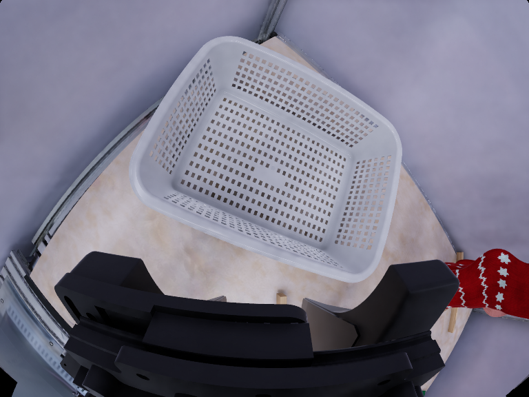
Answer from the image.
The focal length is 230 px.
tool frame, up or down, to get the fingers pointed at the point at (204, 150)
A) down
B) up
B)
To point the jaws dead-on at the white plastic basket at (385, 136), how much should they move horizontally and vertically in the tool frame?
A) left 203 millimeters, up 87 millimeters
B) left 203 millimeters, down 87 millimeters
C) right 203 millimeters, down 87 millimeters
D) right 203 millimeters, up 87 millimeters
D)
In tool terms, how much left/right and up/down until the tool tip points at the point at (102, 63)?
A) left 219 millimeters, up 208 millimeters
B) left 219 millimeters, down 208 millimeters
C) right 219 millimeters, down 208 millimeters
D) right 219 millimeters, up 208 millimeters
A)
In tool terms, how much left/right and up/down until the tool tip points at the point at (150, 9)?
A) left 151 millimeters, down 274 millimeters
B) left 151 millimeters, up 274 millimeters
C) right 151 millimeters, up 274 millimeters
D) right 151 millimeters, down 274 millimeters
B)
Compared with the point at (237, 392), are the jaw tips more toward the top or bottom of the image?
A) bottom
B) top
B)
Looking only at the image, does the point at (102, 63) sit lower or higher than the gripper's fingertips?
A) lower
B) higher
B)
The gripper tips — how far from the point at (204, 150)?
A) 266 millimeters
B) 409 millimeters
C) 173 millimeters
A)
